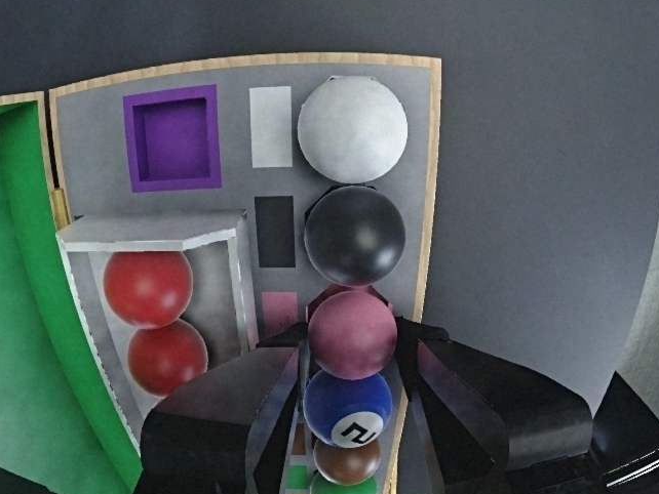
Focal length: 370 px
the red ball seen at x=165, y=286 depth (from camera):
10 cm
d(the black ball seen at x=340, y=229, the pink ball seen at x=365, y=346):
4 cm
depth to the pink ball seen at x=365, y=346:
11 cm
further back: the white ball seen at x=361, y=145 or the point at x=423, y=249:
The point at x=423, y=249
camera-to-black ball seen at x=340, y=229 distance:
10 cm
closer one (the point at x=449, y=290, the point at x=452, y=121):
The point at x=452, y=121
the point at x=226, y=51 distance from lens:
13 cm
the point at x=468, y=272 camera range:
16 cm
